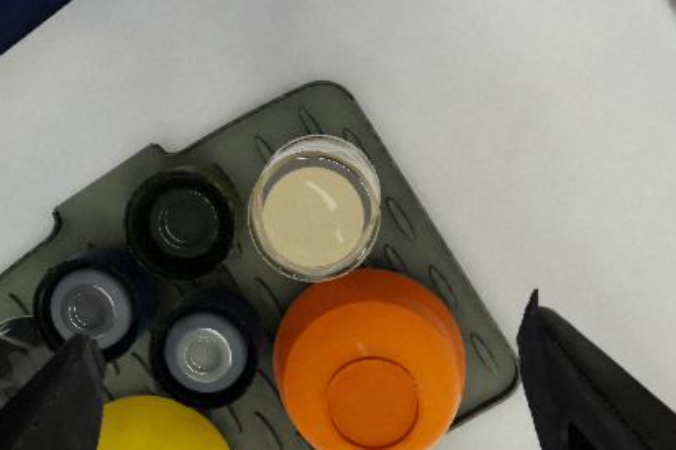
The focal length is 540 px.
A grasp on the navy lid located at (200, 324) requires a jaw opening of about 0.070 m.
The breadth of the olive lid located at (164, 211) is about 0.069 m.
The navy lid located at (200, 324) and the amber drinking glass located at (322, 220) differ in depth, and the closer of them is the amber drinking glass.
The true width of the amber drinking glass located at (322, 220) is 0.062 m.
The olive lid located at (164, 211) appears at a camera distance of 0.313 m.
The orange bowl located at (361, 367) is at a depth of 0.281 m.
